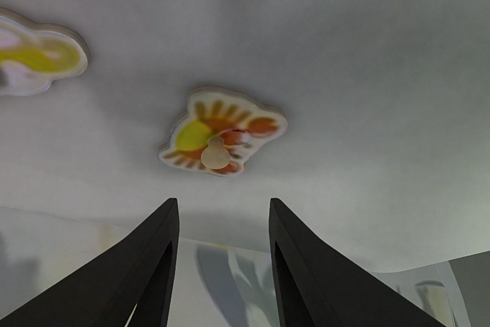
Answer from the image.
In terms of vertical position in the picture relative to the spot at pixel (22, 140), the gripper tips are further down.
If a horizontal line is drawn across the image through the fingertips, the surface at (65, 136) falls above it.
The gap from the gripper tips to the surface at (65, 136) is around 7.9 cm.
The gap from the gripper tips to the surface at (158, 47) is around 6.1 cm.
